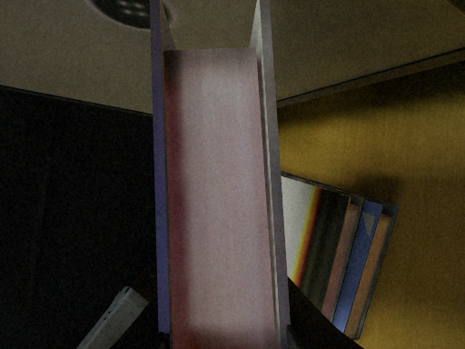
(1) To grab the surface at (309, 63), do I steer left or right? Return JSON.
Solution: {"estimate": "right"}
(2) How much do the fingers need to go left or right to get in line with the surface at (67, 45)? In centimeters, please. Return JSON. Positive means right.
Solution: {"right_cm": -10.5}
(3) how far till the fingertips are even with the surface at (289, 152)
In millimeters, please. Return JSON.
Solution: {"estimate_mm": 381}
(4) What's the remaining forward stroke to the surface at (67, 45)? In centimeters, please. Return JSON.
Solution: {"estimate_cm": 17.3}
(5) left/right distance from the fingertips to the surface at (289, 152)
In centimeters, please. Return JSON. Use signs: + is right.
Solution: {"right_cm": 11.6}
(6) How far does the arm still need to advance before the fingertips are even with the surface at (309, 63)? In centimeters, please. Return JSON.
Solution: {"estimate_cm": 15.3}
